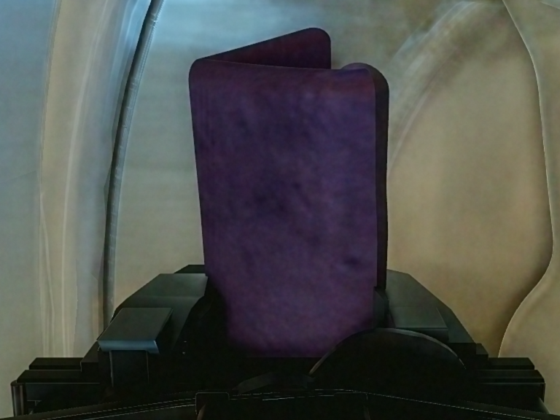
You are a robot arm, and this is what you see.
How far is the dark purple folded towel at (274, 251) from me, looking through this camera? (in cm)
Approx. 14.4 cm
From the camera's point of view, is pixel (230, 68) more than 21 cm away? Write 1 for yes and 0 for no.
0
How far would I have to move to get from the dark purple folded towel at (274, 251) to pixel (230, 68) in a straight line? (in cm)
Approx. 3.9 cm
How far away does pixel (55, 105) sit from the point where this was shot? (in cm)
Approx. 17.2 cm
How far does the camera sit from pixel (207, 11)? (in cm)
Approx. 15.5 cm
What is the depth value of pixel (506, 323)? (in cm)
Approx. 18.3 cm
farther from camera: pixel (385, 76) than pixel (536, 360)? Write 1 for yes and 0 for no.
1
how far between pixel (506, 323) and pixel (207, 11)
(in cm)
Approx. 11.2 cm
